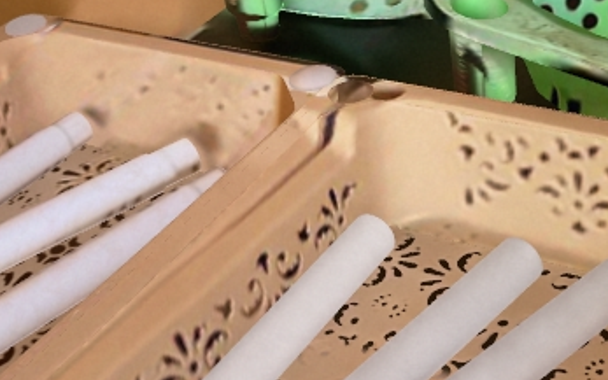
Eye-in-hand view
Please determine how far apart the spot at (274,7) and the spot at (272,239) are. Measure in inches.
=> 9.1 inches
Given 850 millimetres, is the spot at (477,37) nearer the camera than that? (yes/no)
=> Yes
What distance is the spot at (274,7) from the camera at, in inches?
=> 24.5 inches
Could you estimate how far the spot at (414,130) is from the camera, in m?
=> 0.445 metres
